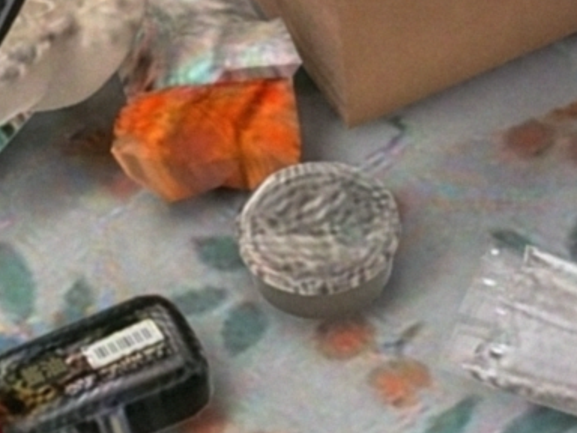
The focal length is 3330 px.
**Are the camera and the dark bottle at (140,372) more than 160 centimetres apart?**
No

**Could you estimate how far the spot at pixel (550,354) is from the camera? Roughly is fine. Reply in plain English.**
As far as I can tell, the spot at pixel (550,354) is 116 centimetres from the camera.

**Can you tell how far the spot at pixel (239,211) is from the camera? Roughly is fine. Reply in plain English.**
The camera sees the spot at pixel (239,211) at a depth of 122 centimetres.

**how far between the dark bottle at (140,372) and the spot at pixel (550,354)
Roughly is fine. Reply in plain English.**
The dark bottle at (140,372) and the spot at pixel (550,354) are 14 centimetres apart.

**Is the spot at pixel (416,130) more than 55 centimetres from where the picture was taken?**
Yes

